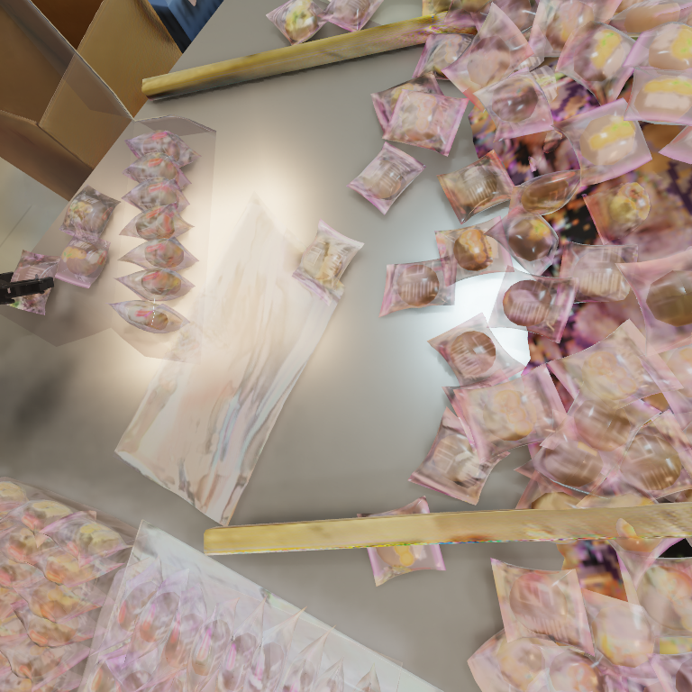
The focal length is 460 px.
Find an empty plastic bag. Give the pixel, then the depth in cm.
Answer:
(253,340), 60.7 cm

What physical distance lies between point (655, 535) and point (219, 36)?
91.1 centimetres

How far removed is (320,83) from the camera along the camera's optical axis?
69.4 cm

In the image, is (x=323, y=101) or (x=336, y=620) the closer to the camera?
(x=336, y=620)

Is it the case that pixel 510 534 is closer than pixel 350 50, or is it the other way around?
pixel 510 534

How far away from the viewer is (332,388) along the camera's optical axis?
0.583m

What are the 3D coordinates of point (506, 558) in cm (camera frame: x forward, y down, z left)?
(49.8, 23.1, -17.5)

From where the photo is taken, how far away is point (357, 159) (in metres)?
0.650

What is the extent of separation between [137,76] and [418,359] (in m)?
0.871

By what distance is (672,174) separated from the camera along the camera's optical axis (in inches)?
18.69

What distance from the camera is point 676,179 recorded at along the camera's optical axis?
0.472m

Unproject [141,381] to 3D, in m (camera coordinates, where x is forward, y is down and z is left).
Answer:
(0.648, 0.050, 0.290)

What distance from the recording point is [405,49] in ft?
2.209

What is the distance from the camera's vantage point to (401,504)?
0.534 meters

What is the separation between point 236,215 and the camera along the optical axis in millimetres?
674

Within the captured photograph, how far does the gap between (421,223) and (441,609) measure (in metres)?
0.465

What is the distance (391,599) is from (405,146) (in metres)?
0.578

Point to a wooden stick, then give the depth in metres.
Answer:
[404, 31], 0.648 metres

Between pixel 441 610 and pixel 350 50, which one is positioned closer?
pixel 441 610
